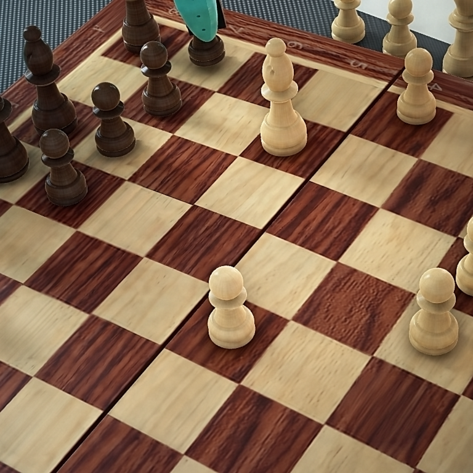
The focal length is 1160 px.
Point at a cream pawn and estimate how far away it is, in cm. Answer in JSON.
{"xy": [417, 93], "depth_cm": 44.3}
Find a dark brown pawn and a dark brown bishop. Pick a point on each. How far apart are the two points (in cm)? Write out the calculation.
Dark brown pawn: pixel (63, 184), depth ≈ 43.0 cm
Dark brown bishop: pixel (59, 116), depth ≈ 45.8 cm
Difference across the image ≈ 2.9 cm
Depth difference = 45.8 − 43.0 = 2.8 cm
Total distance = √(difference across the image² + depth difference²) = √(2.9² + 2.8²) = 4.0 cm
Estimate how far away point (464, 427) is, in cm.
34.9
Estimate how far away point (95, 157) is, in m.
0.453
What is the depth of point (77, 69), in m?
0.498
